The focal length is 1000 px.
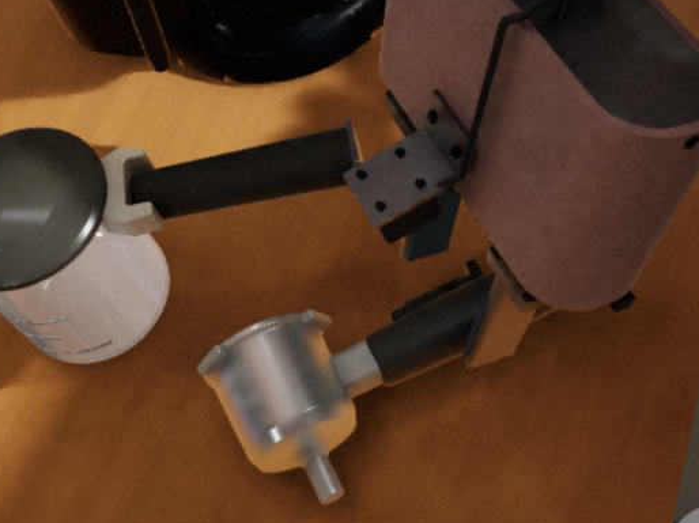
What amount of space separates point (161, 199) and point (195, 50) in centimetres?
16.1

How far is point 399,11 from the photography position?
0.37 m

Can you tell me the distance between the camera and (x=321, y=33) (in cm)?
56.1

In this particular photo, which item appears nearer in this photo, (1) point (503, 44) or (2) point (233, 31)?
(1) point (503, 44)

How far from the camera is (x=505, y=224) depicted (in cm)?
33.6

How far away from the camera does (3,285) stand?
1.412ft

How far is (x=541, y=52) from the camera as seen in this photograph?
28.8 centimetres

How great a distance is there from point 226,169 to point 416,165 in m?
0.12

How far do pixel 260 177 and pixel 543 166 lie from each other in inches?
6.68

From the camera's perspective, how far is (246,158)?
1.466ft

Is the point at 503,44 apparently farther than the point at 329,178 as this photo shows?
No

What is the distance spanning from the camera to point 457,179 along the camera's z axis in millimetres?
345

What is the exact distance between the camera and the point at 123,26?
1.943ft

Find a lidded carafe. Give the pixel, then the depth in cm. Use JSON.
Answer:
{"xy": [82, 313], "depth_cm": 46.2}

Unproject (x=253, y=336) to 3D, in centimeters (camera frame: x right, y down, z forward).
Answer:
(-4.1, 3.2, 42.8)

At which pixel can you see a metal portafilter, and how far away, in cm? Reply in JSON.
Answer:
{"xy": [309, 416], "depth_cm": 41.3}

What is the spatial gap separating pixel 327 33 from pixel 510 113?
0.882 feet

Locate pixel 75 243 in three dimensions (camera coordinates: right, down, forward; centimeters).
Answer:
(-11.8, -0.7, 43.2)
